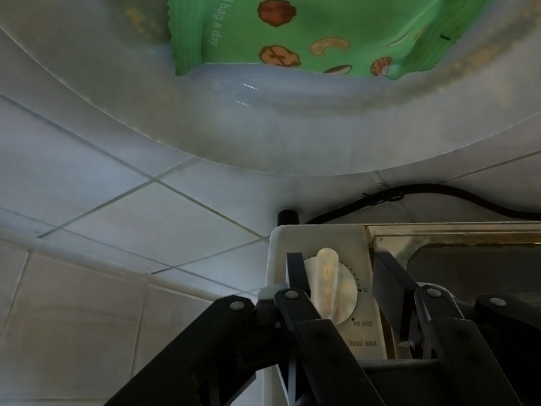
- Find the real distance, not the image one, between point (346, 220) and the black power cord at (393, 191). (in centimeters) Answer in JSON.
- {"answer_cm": 5.4}
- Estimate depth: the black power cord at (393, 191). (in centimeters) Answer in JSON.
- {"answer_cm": 22.8}
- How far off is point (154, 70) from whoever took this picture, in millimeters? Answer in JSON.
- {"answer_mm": 131}
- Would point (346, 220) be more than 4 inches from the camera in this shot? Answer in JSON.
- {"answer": true}
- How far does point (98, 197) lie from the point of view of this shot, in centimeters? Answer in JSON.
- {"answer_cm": 24.2}
